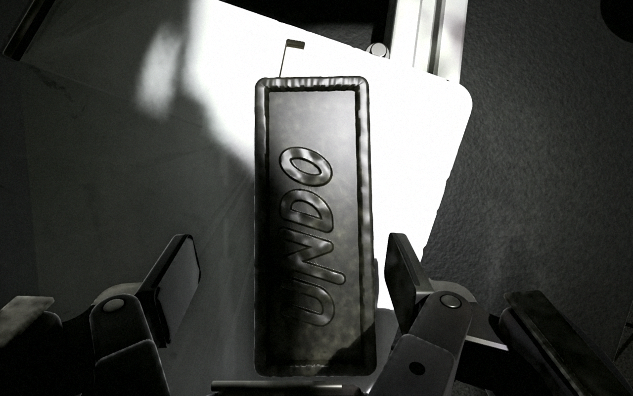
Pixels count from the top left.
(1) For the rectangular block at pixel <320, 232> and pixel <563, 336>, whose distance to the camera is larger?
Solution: The rectangular block at pixel <320, 232> is deeper.
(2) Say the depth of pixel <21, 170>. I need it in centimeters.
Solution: The camera is 17.2 cm from pixel <21, 170>.
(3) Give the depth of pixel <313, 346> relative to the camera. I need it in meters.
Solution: I'd estimate 0.138 m.
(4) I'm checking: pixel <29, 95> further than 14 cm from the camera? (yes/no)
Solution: Yes
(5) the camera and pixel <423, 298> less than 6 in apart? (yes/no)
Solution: Yes
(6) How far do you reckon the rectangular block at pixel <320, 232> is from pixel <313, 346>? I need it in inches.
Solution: Best guess: 1.8 in.
